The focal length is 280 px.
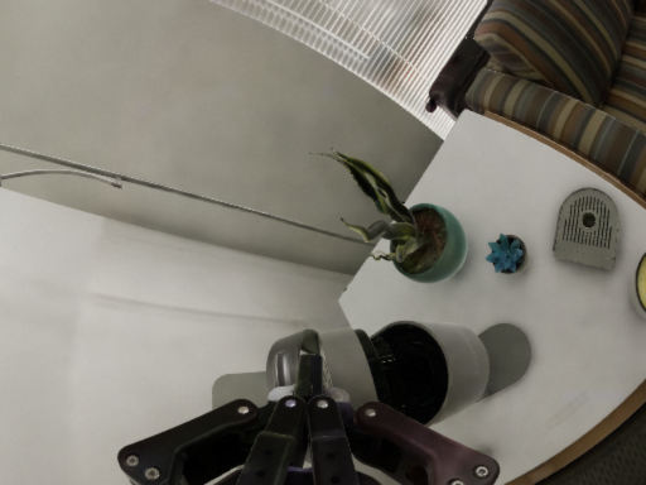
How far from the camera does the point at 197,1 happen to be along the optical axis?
0.511 meters

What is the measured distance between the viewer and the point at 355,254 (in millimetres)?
1272

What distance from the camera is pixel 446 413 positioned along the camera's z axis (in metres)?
0.192

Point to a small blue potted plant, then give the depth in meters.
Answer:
[510, 250], 0.362 meters

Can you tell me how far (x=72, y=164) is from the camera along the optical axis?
405 mm

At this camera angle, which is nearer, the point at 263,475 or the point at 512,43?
the point at 263,475

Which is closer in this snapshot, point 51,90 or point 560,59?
point 560,59

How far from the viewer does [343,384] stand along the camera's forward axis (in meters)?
0.165

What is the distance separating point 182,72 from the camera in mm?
623

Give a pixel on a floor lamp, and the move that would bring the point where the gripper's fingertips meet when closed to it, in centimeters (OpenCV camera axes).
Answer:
[177, 191], offset (-30.6, -17.8, 40.1)

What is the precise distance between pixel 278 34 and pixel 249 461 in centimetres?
88.1

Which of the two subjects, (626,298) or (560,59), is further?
(560,59)

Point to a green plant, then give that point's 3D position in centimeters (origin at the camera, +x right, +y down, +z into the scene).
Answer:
(427, 259), at (17.6, 2.9, 45.6)

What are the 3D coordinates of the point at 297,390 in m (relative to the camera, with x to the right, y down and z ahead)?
(-0.011, 0.064, 0.110)

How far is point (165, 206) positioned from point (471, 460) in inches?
38.91

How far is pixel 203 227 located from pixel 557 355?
1.032 meters

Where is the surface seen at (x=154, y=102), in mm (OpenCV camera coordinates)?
(-482, -399, 643)

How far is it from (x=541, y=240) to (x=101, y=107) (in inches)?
43.08

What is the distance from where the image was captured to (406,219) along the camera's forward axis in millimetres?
455

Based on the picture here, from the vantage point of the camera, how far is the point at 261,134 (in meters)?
0.820
